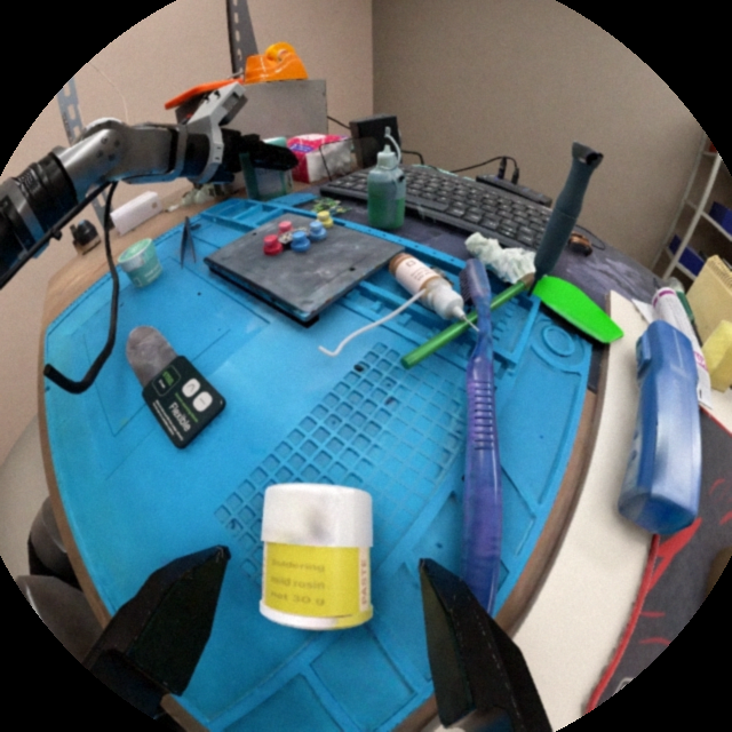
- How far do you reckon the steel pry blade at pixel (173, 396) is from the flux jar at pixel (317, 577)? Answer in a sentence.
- The straight-line distance between the steel pry blade at pixel (173, 396) and the flux jar at pixel (317, 577) is 0.117 metres.
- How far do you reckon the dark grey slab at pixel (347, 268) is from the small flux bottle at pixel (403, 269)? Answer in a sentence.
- The straight-line distance between the dark grey slab at pixel (347, 268) and the small flux bottle at pixel (403, 269) is 0.035 metres.
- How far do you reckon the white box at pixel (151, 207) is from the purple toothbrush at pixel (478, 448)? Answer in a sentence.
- The straight-line distance between the white box at pixel (151, 207) and the purple toothbrush at pixel (478, 448) is 0.546 metres.
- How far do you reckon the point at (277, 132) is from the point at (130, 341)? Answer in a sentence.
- The straight-line distance between the point at (277, 132) and the point at (130, 341) is 0.382 metres.
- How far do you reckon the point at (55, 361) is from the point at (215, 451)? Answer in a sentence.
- The straight-line distance between the point at (55, 361) and the point at (215, 451) is 0.224 metres.
